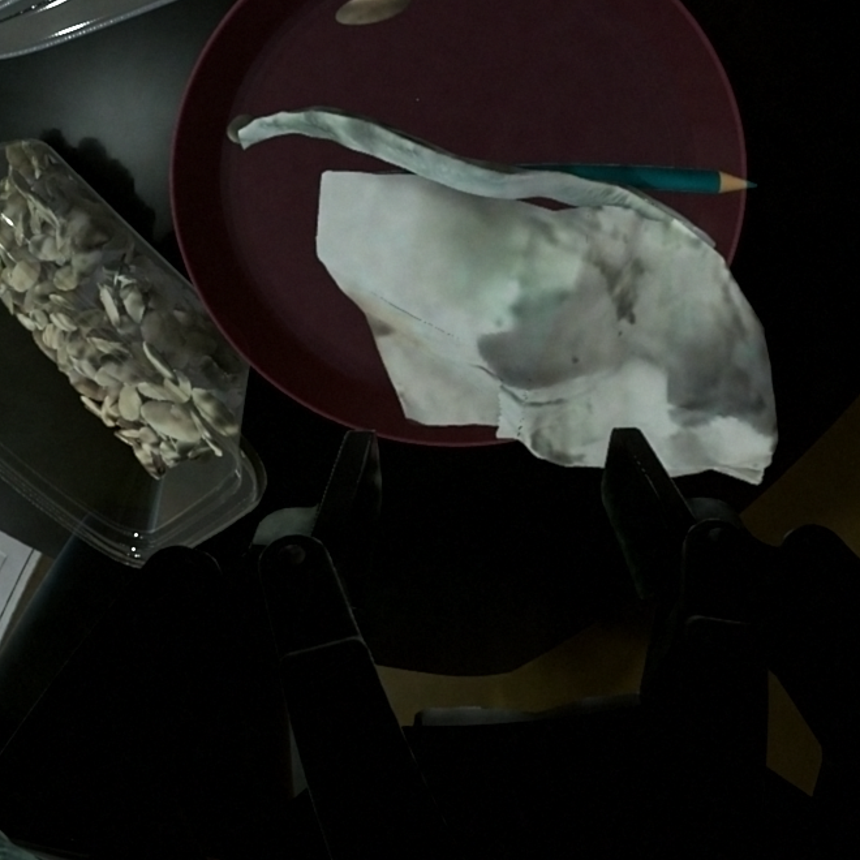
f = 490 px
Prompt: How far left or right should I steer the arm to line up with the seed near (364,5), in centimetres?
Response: left 3.5 centimetres

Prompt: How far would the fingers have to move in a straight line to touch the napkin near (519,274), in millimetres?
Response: 47 millimetres

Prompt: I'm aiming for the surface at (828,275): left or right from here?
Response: right

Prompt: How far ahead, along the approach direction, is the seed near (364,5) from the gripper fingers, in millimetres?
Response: 46 millimetres

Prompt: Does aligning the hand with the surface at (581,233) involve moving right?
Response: yes

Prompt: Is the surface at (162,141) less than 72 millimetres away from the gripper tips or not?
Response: no

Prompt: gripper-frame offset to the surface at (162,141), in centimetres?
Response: left 11.1 centimetres, up 8.3 centimetres, forward 5.9 centimetres

